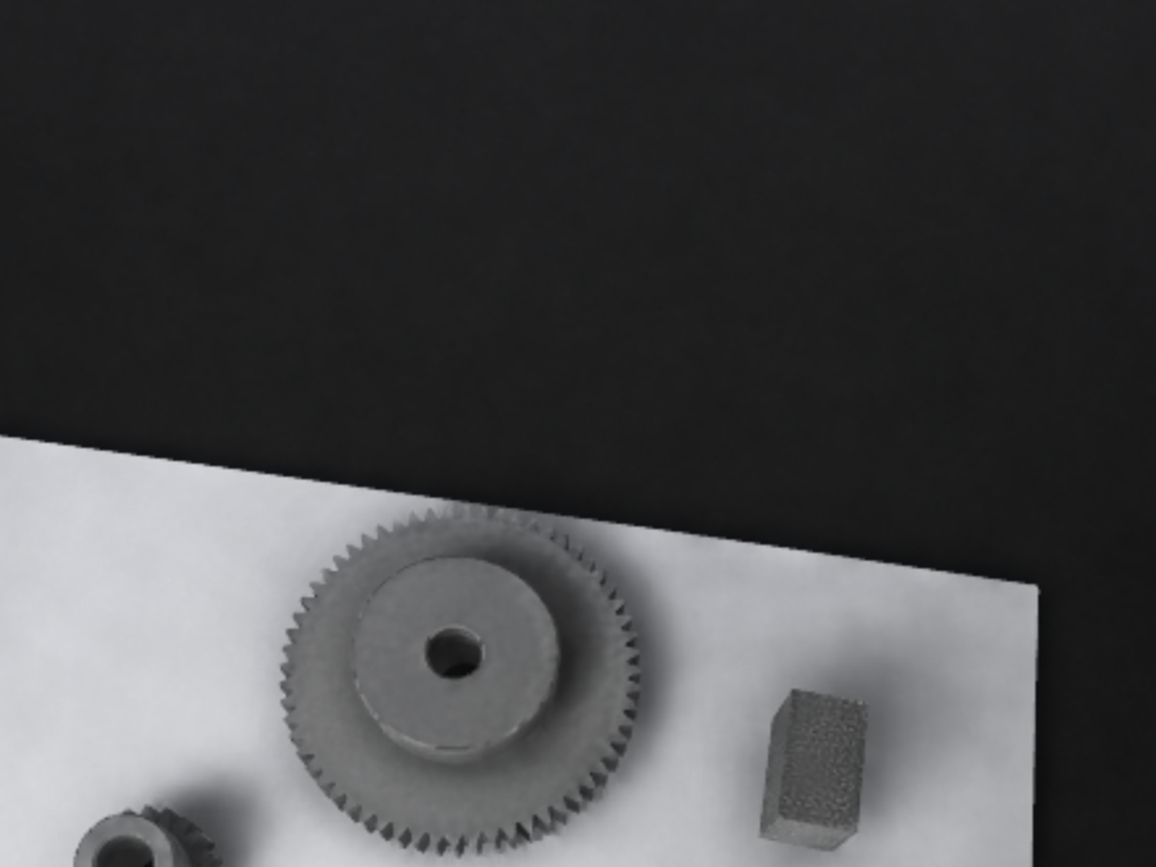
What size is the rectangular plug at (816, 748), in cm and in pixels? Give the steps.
Physical size ≈ 2.5 cm
Edge pixels: (806, 845), (823, 694)
Size in the image = √((823 - 806)² + (845 - 694)²) = 152 px
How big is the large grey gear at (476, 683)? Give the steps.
Physical size ≈ 6.2 cm
Edge pixels: (286, 656), (636, 706)
Size in the image = √((636 - 286)² + (706 - 656)²) = 354 px
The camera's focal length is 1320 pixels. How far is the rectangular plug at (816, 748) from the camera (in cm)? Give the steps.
Distance from the camera = focal length × physical size / size in the image = 1320 × 2.5 / 152 = 21.7 cm
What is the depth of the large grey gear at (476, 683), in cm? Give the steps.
Distance from the camera = focal length × physical size / size in the image = 1320 × 6.2 / 354 = 23.1 cm
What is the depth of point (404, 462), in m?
0.261
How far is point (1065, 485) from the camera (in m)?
0.257
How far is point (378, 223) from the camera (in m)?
0.282
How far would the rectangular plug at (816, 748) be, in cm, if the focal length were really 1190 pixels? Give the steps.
Distance from the camera = focal length × physical size / size in the image = 1190 × 2.5 / 152 = 19.6 cm
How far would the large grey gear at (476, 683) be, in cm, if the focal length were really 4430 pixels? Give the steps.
Distance from the camera = focal length × physical size / size in the image = 4430 × 6.2 / 354 = 77.6 cm
